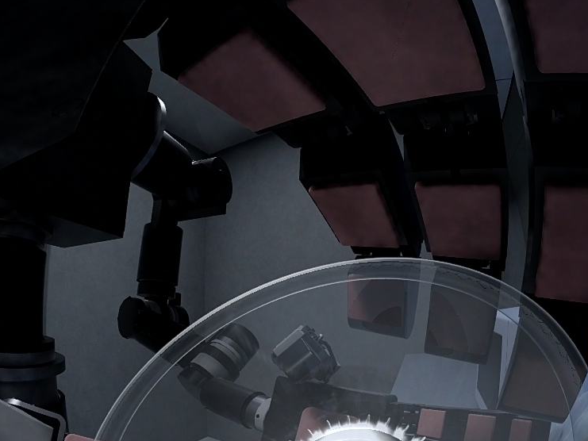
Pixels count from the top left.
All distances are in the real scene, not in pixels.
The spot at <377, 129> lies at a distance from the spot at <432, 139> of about 0.6 in.
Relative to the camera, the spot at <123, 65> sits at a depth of 15.2 in.
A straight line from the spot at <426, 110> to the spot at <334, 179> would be 1.4 in long.
